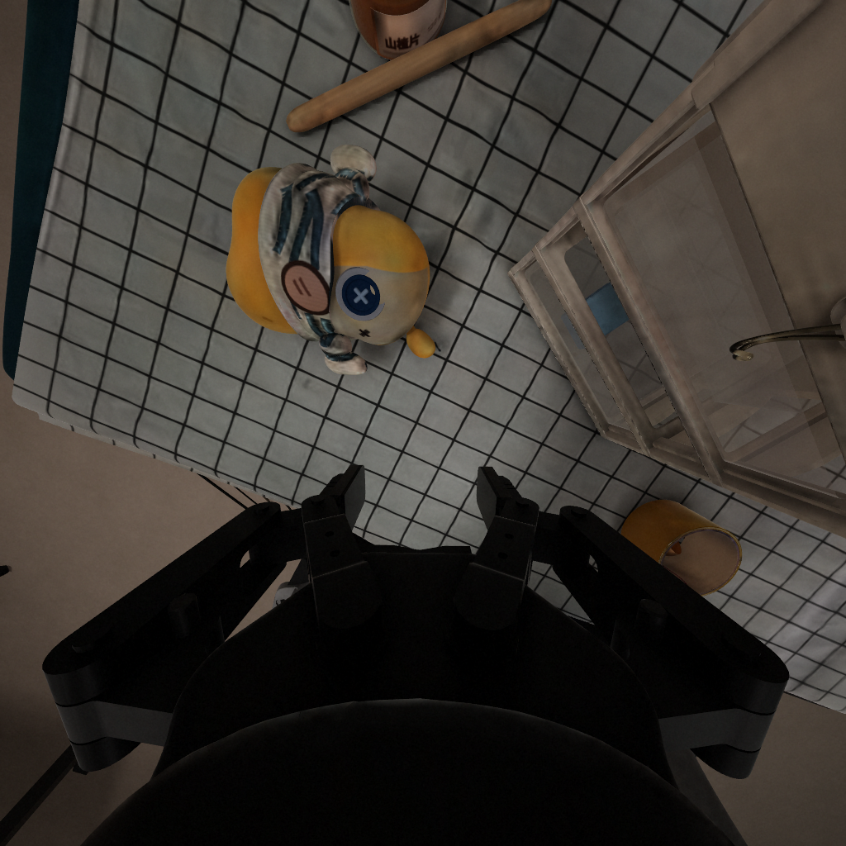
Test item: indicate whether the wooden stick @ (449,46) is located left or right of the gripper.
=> right
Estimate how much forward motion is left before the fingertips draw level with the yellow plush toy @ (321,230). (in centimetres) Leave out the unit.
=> 6.6
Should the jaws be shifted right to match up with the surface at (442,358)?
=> yes
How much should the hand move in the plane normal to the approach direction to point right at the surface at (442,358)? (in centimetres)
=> right: 2.2, up: 6.6
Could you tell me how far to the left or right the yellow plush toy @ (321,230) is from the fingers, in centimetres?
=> left: 6.6
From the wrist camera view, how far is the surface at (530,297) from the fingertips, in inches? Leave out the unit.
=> 9.2
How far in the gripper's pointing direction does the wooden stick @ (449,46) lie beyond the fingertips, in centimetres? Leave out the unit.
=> 15.2
